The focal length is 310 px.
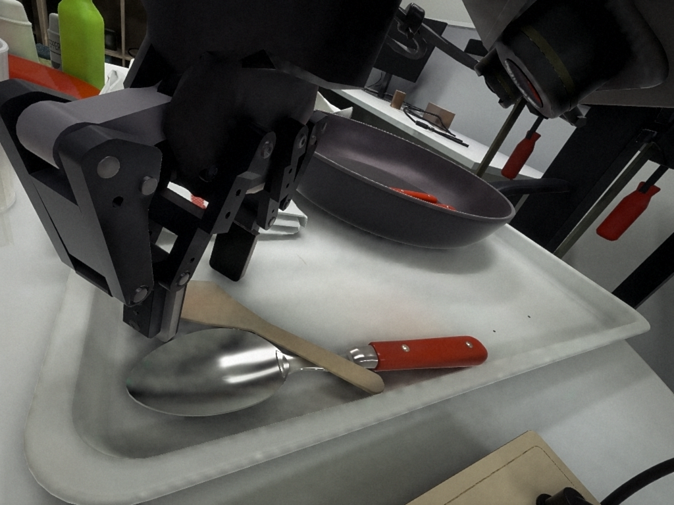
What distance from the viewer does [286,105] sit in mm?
118

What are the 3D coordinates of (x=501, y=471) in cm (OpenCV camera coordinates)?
(6.2, 8.2, 11.8)

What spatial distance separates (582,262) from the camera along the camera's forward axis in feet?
4.730

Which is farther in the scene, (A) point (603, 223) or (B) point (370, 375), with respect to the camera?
(A) point (603, 223)

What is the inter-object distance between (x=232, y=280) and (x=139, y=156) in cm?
12.6

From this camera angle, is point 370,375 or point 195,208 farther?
point 370,375

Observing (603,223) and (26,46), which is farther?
(603,223)

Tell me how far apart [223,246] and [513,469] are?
0.169 meters

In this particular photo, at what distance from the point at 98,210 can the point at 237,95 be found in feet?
0.155

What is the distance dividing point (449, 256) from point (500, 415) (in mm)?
176

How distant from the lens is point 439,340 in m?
0.189

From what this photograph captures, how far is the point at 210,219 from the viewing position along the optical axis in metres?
0.104

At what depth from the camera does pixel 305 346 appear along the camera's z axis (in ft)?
0.511

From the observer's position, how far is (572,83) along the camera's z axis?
53 mm

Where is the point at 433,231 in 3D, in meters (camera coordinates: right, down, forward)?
(0.085, -0.018, 0.277)

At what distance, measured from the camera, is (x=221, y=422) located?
121mm

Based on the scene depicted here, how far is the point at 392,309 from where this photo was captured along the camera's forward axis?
0.218 meters

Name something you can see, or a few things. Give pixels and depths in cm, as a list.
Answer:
- spoon (204,371): 13.3 cm
- dark frying pan (360,167): 48.6 cm
- wooden utensil (226,310): 16.2 cm
